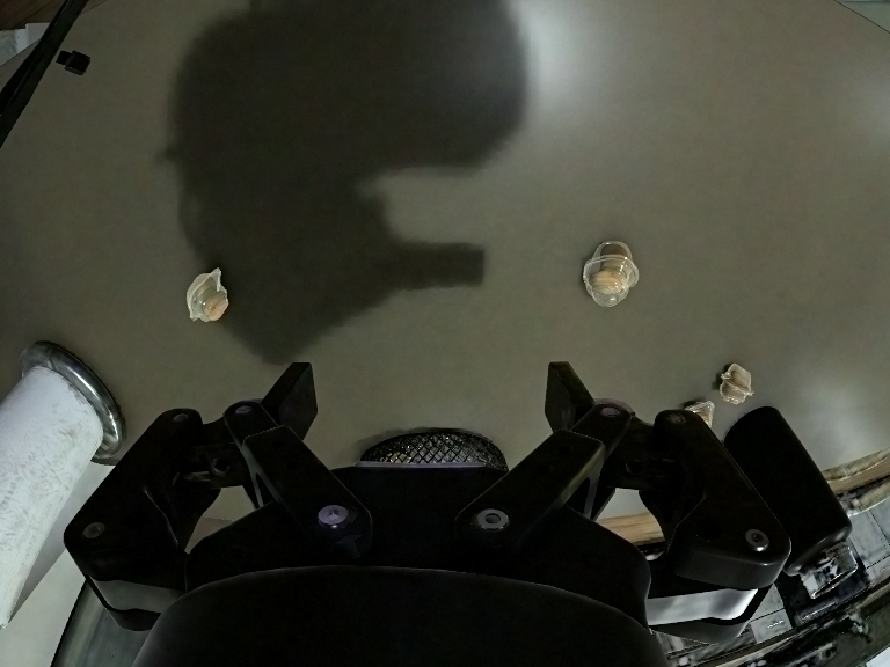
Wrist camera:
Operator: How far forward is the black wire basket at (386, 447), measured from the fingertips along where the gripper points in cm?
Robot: 22.6
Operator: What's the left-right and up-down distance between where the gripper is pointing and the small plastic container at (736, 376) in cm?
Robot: right: 29.8, then down: 8.6
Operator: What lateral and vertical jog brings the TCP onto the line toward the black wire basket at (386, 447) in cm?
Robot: left: 5.5, then down: 18.1
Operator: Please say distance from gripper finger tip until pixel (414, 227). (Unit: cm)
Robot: 17.5
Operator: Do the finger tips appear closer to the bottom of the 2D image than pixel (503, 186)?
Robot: yes
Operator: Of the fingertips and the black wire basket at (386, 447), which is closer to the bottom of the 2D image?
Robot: the black wire basket at (386, 447)
